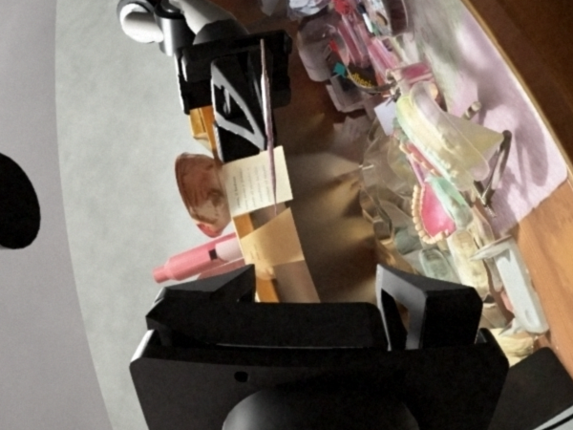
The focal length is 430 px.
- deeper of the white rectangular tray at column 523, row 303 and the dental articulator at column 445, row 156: the white rectangular tray
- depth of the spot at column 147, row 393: 11.1 cm
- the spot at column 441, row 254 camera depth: 52.0 cm
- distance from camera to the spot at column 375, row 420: 9.3 cm
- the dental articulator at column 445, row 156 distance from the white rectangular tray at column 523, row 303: 21.9 cm
